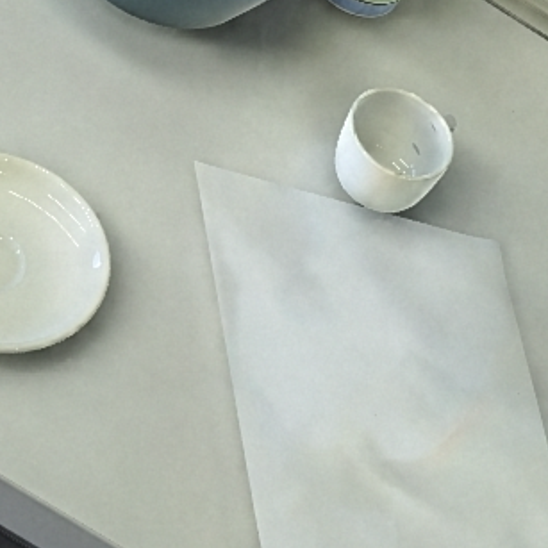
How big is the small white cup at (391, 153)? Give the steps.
True size ≈ 7.1 cm
Edges: (365, 206), (419, 98)
Apparent size = sqrt((419 - 365)^2 + (206 - 98)^2) = 121 px
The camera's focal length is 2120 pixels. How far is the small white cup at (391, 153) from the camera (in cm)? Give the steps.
Depth = focal length * true size / apparent size = 2120 * 7.1 / 121 = 124.4 cm
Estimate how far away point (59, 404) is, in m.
1.055
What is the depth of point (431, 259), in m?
1.212
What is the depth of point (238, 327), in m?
1.126
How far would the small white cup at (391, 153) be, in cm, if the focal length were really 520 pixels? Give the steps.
Depth = focal length * true size / apparent size = 520 * 7.1 / 121 = 30.5 cm
